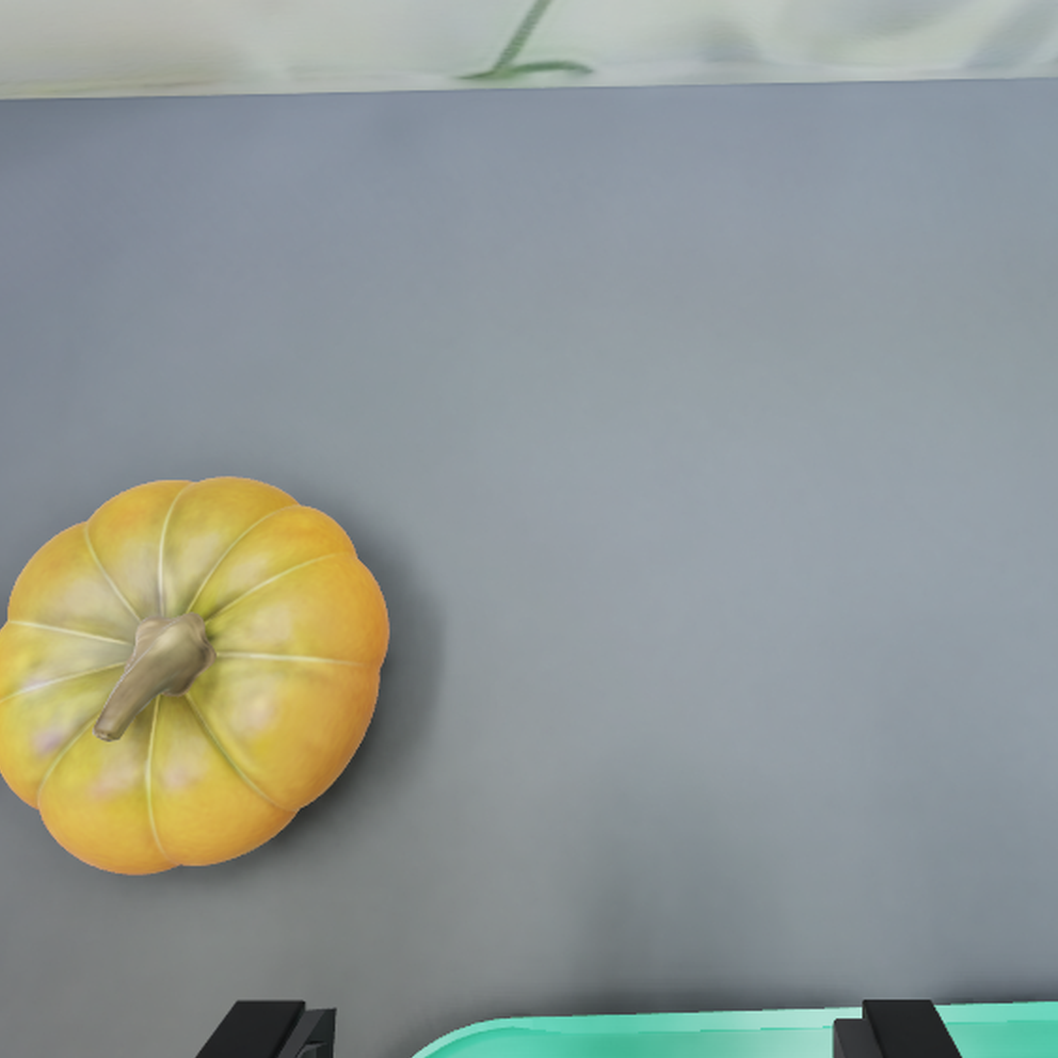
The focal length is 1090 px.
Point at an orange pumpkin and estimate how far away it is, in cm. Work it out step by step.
Pixel: (145, 729)
Endpoints: (64, 531), (306, 805)
Size in pixels = √((306 - 64)² + (805 - 531)²) = 366 px
Physical size ≈ 7.3 cm
Depth = focal length × physical size / size in pixels = 1090 × 7.3 / 366 = 21.7 cm
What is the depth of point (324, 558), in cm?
22.3
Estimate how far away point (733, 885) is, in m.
0.237
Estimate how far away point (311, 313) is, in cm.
28.6
